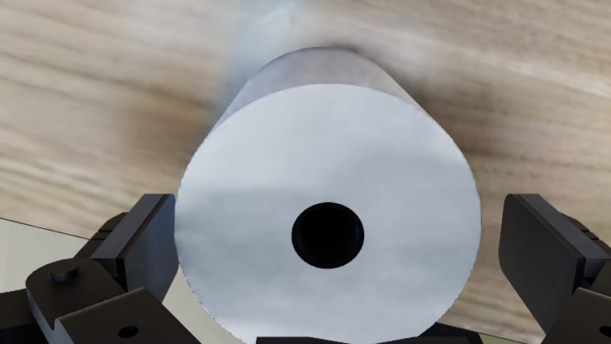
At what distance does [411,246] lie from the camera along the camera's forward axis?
0.384 ft

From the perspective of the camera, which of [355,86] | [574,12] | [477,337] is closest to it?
[355,86]

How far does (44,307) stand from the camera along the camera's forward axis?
81mm

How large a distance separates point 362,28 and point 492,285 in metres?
0.118

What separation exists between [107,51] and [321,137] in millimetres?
111

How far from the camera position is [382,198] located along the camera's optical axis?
0.113 m

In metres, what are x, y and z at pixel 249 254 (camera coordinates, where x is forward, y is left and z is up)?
(0.118, 0.013, -0.019)

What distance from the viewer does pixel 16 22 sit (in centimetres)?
18.0

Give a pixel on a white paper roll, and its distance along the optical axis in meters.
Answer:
[259,205], 0.114 meters

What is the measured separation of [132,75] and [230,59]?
36mm

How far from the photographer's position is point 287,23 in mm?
179

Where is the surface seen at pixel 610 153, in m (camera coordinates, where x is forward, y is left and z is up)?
(0.194, -0.116, 0.007)

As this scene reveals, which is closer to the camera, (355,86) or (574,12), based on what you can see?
(355,86)

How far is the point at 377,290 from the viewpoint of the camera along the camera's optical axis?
0.397 ft

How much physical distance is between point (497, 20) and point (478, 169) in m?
0.055

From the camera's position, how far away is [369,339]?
0.411ft

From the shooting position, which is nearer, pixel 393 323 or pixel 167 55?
pixel 393 323

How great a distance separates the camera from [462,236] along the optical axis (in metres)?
0.116
